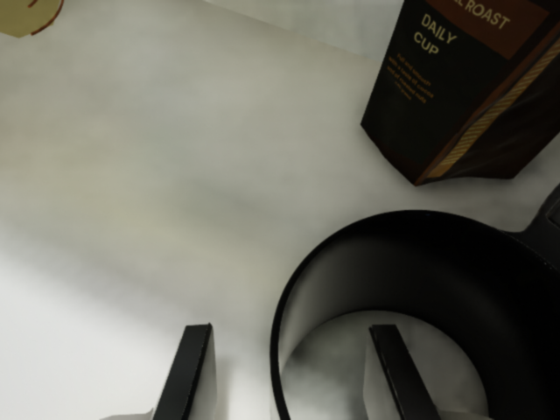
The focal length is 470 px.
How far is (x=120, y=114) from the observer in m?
0.23

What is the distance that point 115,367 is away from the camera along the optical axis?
152mm

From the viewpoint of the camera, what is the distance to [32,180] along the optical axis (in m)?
0.20

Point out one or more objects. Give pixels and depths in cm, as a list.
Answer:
- black cup-like pot (526, 340): 15.1 cm

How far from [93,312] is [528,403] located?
14.5 cm

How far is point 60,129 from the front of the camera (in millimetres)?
216

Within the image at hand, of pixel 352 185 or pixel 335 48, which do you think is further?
pixel 335 48

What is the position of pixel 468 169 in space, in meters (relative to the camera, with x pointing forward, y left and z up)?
(0.222, -0.089, 0.019)

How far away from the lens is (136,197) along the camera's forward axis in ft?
0.65

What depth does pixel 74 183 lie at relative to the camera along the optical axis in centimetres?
19.7

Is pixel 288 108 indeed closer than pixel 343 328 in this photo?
No

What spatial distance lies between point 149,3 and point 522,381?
0.935ft

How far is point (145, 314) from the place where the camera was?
0.17m

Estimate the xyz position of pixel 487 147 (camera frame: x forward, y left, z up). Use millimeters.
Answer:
(209, -93, 28)

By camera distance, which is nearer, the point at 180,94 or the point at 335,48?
the point at 180,94

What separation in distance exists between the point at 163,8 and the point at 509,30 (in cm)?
21.1

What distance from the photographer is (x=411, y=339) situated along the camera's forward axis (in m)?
0.17
